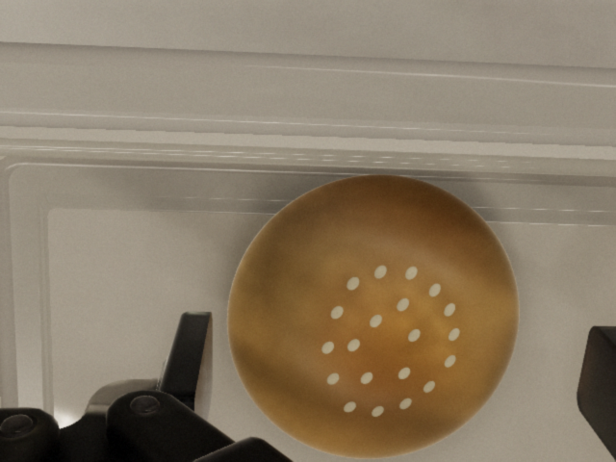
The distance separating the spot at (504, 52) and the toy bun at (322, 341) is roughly 8.2 cm.
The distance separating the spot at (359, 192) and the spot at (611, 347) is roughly 6.4 cm.
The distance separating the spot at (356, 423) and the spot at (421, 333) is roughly 2.7 cm.
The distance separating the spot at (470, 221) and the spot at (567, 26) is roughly 5.4 cm.
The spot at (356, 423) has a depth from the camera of 16.6 cm.
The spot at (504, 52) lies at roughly 17.3 cm from the camera.
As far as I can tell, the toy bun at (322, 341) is 15.9 cm from the camera.
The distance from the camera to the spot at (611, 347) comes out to 15.2 cm.
